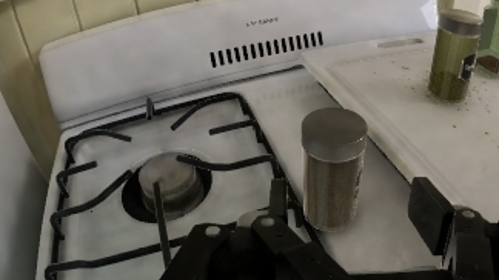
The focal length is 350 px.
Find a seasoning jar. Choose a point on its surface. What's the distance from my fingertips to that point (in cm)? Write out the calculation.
Where the fingertips would meet: at (348, 190), depth ≈ 17.0 cm
Seasoning jar: at (327, 177), depth ≈ 23.5 cm
Forward = object depth - fingertip depth = 23.5 - 17.0 = 6.5 cm
Right of the fingertips ≈ -0.5 cm
Down from the fingertips ≈ -0.3 cm
Total distance = √(forward² + right² + down²) = √(6.5² + (-0.5)² + (-0.3)²) = 6.5 cm
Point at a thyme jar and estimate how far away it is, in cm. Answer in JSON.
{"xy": [447, 77], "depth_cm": 32.0}
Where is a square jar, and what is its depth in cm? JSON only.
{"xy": [496, 42], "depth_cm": 35.6}
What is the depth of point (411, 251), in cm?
26.0
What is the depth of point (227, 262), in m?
0.110
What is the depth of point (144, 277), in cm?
27.3
